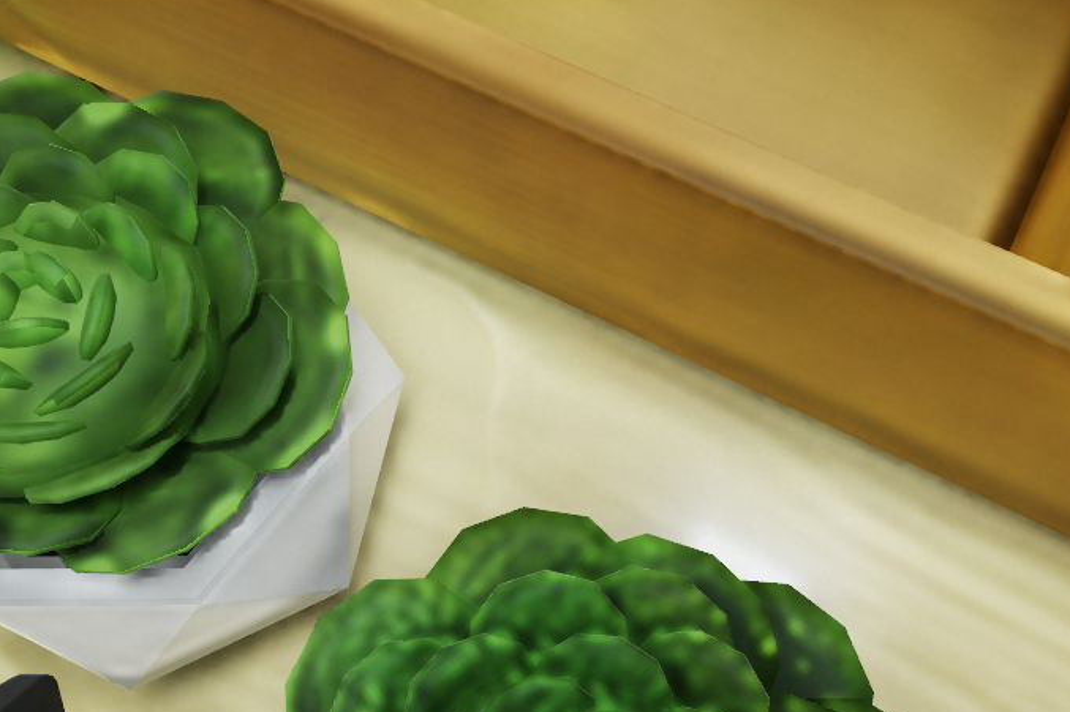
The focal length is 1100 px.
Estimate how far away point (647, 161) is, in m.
0.127
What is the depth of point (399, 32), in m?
0.132
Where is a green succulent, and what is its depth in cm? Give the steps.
Pixel: (157, 483)
Endpoints: (150, 95), (150, 682)
Span in pixels = 682 - 95 = 587 px
Physical span ≈ 7.2 cm
Depth = focal length × physical span / span in pixels = 1100 × 7.2 / 587 = 13.5 cm
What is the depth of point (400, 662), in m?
0.111
